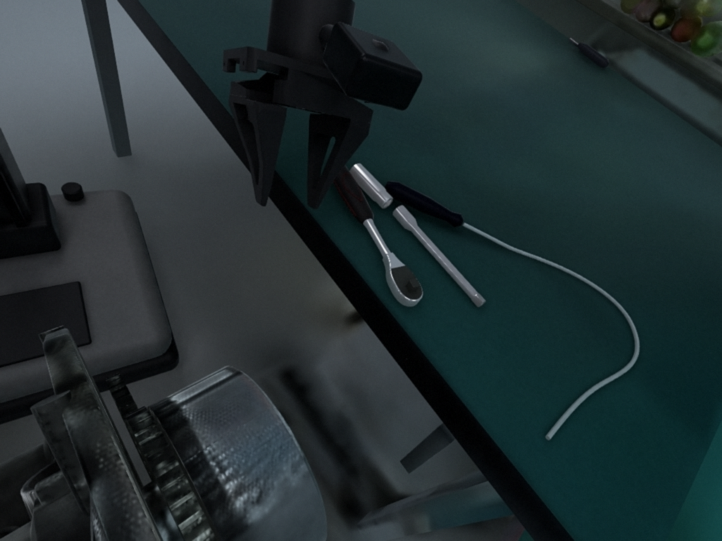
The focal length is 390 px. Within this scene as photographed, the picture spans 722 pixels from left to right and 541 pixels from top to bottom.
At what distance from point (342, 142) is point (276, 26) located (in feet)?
0.276

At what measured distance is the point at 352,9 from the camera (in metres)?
0.263

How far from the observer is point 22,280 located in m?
0.782

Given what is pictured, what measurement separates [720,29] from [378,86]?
4.863ft

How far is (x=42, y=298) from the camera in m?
0.766

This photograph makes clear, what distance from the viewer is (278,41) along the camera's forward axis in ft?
0.842

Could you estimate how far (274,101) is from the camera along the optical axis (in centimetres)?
26.2

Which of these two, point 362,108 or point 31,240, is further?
point 31,240

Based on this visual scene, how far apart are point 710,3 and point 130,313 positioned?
170.8 cm

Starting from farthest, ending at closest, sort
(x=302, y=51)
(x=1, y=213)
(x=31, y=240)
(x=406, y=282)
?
(x=31, y=240)
(x=1, y=213)
(x=406, y=282)
(x=302, y=51)

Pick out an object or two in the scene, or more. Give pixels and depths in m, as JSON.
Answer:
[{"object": "long silver extension bar", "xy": [478, 299], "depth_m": 0.428}, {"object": "silver ratchet wrench", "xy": [406, 283], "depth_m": 0.401}, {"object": "silver deep socket", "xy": [372, 187], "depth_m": 0.475}]

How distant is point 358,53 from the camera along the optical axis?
0.627ft

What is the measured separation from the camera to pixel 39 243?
80.2 centimetres

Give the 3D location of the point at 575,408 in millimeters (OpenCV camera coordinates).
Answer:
(212, 136, 387)

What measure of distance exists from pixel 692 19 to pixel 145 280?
165.3 cm

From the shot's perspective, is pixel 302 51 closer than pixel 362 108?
Yes

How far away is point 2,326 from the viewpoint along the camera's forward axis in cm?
71.5

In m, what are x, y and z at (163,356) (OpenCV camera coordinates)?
(-0.435, 0.188, 0.861)
